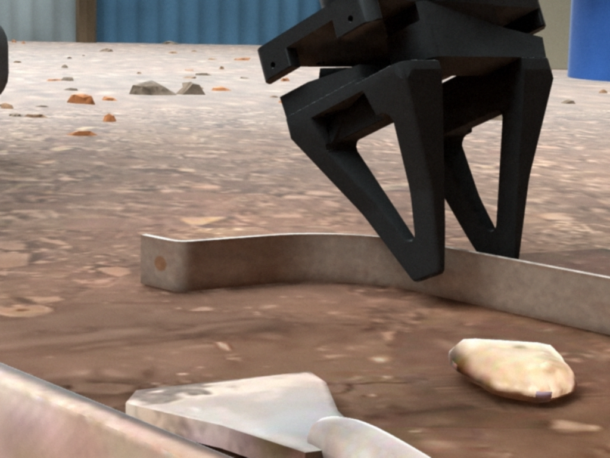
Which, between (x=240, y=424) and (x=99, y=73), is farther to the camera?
(x=99, y=73)

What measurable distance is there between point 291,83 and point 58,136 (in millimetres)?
1051

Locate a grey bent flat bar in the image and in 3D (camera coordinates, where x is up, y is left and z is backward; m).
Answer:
(551, 287), at (-0.021, -0.088, -0.468)

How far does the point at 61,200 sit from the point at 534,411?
0.447 m

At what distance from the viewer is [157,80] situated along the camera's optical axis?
7.158ft

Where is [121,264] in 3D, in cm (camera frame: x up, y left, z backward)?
(-1.5, 7.9, -56.5)

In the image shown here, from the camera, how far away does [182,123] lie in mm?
1323

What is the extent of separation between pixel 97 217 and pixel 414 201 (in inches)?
10.41

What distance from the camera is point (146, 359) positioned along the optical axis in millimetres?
410

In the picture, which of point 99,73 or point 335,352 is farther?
point 99,73

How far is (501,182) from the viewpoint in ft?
1.677

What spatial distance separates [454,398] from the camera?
374 mm

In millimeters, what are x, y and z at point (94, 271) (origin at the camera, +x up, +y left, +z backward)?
(-18, 88, -549)

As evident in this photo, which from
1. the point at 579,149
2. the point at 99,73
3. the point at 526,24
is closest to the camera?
the point at 526,24

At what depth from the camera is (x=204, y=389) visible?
1.163 ft

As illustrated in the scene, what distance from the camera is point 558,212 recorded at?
75.0cm

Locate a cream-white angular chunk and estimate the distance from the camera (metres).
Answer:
(528, 365), 0.370 metres

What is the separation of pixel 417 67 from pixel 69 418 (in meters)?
0.269

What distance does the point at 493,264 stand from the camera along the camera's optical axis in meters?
0.487
